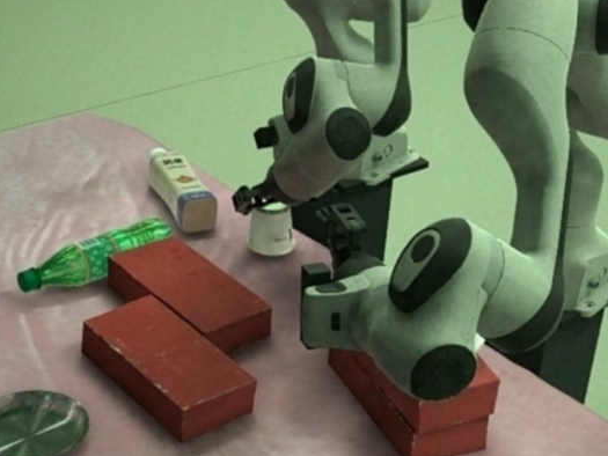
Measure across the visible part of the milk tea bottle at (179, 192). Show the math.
Real size ≈ 6.5 cm
Endpoints: (166, 202), (199, 180)
Apparent size = √((199 - 166)² + (202 - 180)²) = 40 px
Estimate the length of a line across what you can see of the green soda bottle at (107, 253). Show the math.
Real size ≈ 21.3 cm
Endpoints: (37, 277), (171, 232)
Apparent size = √((171 - 37)² + (277 - 232)²) = 141 px
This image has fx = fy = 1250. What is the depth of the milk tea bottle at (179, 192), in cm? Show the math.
Depth = focal length × real size / apparent size = 1250 × 6.5 / 40 = 203.1 cm
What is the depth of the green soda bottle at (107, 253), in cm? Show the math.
Depth = focal length × real size / apparent size = 1250 × 21.3 / 141 = 188.8 cm
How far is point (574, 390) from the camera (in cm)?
202.1
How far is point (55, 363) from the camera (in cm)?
165.5
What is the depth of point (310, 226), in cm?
225.6
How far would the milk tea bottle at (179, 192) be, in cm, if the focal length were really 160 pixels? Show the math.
Depth = focal length × real size / apparent size = 160 × 6.5 / 40 = 26.0 cm
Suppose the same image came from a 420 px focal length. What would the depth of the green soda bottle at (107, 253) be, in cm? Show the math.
Depth = focal length × real size / apparent size = 420 × 21.3 / 141 = 63.4 cm
